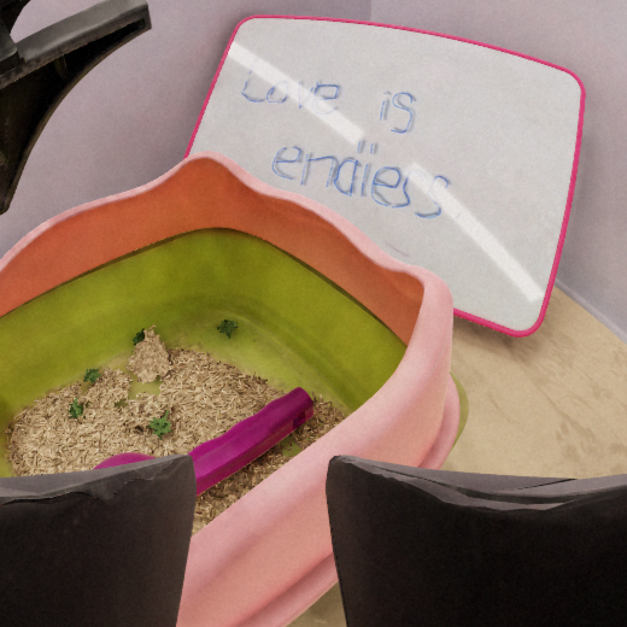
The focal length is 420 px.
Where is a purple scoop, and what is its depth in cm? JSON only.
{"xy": [207, 460], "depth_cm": 25.1}
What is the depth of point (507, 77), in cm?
32.6
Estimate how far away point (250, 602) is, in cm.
14.2
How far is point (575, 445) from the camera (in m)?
0.291
